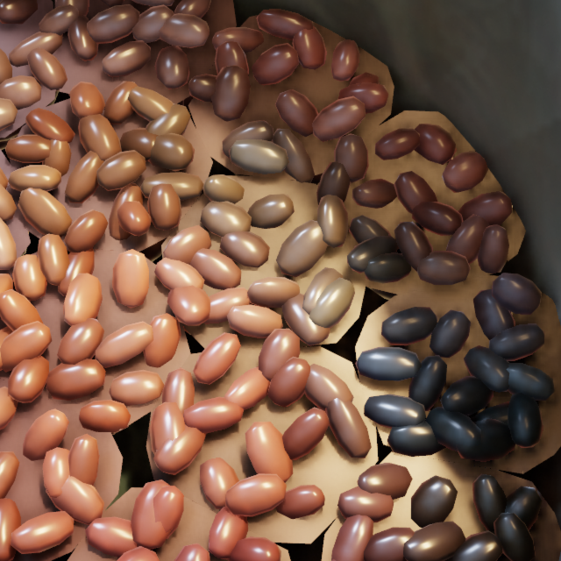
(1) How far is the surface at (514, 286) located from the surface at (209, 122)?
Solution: Approximately 2.8 in.
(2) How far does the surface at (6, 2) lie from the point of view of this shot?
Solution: Looks like 11.5 in.
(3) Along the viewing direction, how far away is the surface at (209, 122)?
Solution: I'd say 11.2 in.
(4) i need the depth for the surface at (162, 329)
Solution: Looks like 10.2 in.
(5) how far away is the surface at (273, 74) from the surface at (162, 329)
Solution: ~2.4 in
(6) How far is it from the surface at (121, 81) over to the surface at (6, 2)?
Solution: They're about 1.2 in apart.
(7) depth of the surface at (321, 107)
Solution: 11.2 in from the camera.
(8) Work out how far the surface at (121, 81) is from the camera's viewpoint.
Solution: 11.4 in.
